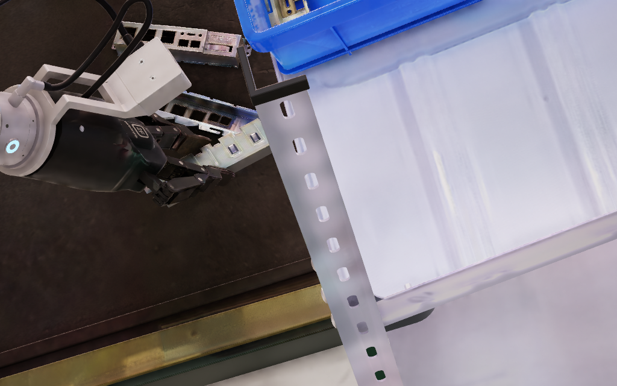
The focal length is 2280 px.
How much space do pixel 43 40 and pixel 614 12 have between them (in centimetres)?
68.4

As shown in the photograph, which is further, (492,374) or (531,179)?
(492,374)

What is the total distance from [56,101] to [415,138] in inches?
11.61

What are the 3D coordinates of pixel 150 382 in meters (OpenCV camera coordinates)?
(-0.144, 0.173, 2.080)

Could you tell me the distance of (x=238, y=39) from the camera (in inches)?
87.36

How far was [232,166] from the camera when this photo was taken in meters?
2.049

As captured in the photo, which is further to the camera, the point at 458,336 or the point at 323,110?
the point at 458,336

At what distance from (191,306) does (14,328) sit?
17.1 cm

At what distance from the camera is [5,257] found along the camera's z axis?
2.168 m

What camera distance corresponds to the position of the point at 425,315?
2.098 meters

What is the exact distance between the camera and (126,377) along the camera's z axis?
2.080 meters

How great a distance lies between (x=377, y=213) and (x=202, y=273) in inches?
13.64

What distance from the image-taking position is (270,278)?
210.2cm

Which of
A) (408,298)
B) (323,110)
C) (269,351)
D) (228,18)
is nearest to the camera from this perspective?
(408,298)

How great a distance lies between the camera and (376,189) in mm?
1827

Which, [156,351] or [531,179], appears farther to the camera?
[156,351]

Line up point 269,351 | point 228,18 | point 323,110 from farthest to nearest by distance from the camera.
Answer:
point 228,18 > point 269,351 > point 323,110

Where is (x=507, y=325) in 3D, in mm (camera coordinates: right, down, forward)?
(190, 127, 2174)

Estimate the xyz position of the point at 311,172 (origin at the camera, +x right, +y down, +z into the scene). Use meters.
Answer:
(0.002, -0.014, 1.541)

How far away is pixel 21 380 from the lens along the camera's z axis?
6.881 ft

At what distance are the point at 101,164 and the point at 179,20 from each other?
0.400 m

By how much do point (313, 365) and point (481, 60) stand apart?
39.3 cm

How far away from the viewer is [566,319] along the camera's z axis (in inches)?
85.36
